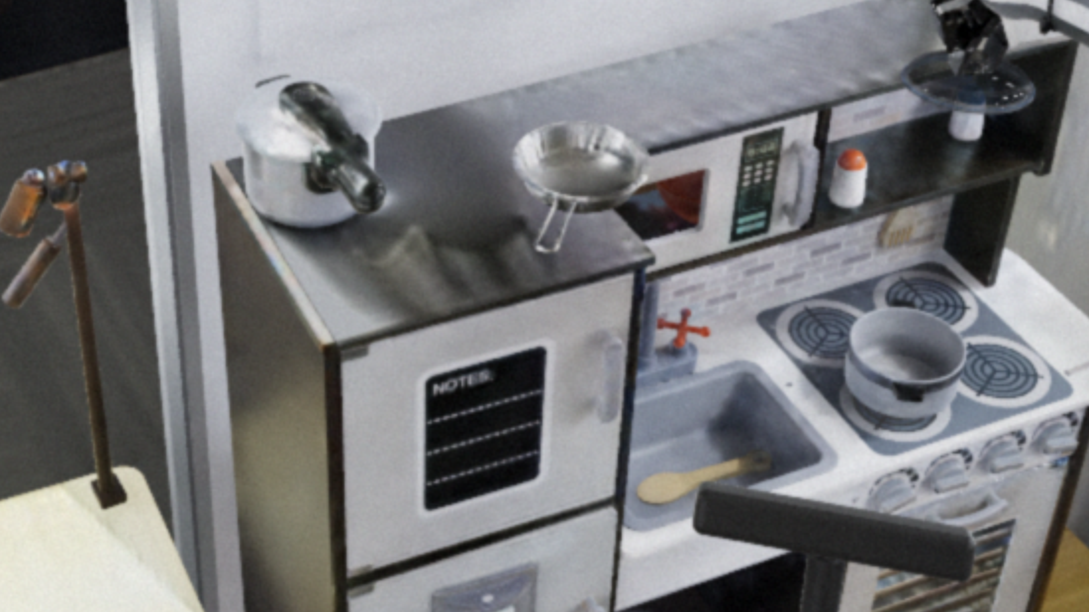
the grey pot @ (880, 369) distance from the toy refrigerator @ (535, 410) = 0.55 m
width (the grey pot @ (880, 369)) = 0.12 m
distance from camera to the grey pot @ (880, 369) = 2.12 m
